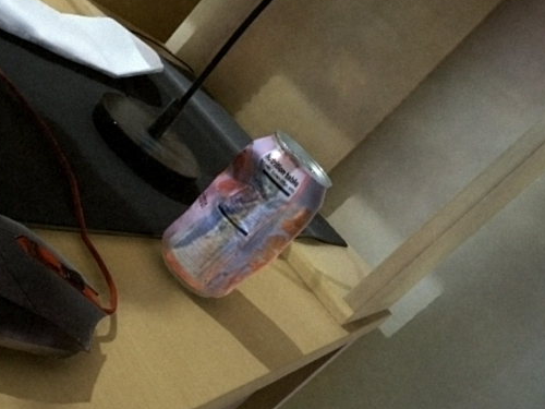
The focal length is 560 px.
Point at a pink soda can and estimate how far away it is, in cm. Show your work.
Pixel: (252, 224)
Edge pixels: (182, 283), (307, 153)
Size in pixels = √((307 - 182)² + (283 - 153)²) = 180 px
True size ≈ 13.0 cm
Distance = focal length × true size / size in pixels = 560 × 13.0 / 180 = 40.4 cm
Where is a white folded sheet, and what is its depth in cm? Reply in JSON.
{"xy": [107, 36], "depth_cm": 67.7}
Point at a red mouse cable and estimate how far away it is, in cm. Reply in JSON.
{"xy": [73, 187], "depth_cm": 37.5}
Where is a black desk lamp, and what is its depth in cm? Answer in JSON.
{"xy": [122, 117], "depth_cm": 50.7}
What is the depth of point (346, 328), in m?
0.583
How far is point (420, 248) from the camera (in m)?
0.549
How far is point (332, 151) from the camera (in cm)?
85.6
